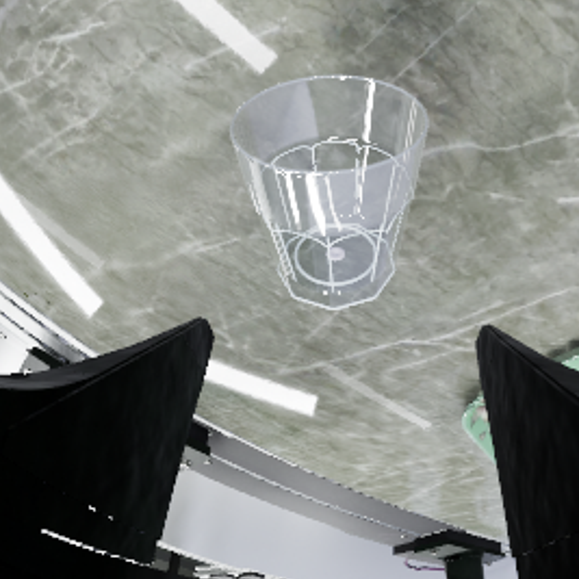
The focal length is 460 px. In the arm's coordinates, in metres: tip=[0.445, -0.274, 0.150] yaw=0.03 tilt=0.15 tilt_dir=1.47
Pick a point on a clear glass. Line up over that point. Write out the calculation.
Clear glass: pixel (358, 139)
Spot straight below the gripper: (344, 222)
Offset right in the picture ≈ 0.005 m
Offset up in the picture ≈ 0.001 m
Picture right, in the arm's axes = (cos(yaw), sin(yaw)) = (cos(0.03), sin(0.03)) = (1.000, 0.030)
Picture up, in the arm's axes = (-sin(yaw), cos(yaw)) = (-0.030, 1.000)
Move = offset right · picture right + offset up · picture up = 0.005 · (1.000, 0.030) + 0.001 · (-0.030, 1.000) = (0.005, 0.001) m
New position = tip + move = (0.445, -0.274) + (0.005, 0.001) = (0.450, -0.273) m
Length of the move = √(0.005² + 0.001²) = 0.005 m
Lined up already (within 0.02 m)? 0.005 < 0.02, so yes
